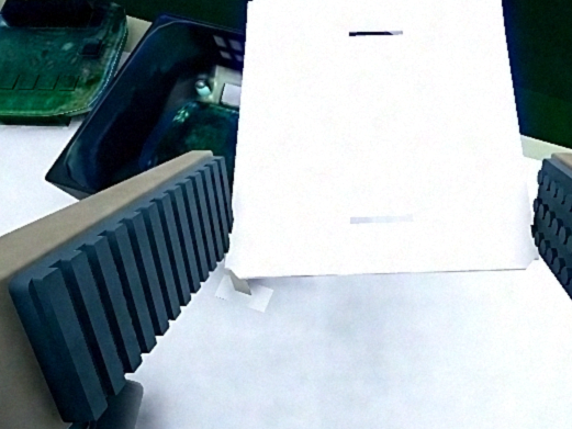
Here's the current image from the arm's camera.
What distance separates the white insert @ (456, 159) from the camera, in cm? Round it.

around 10 cm

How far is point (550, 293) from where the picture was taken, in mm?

around 174 mm

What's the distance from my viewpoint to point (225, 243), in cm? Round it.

around 10 cm

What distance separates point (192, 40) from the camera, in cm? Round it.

around 23 cm

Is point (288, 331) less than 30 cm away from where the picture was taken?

yep

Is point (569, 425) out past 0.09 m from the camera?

yep

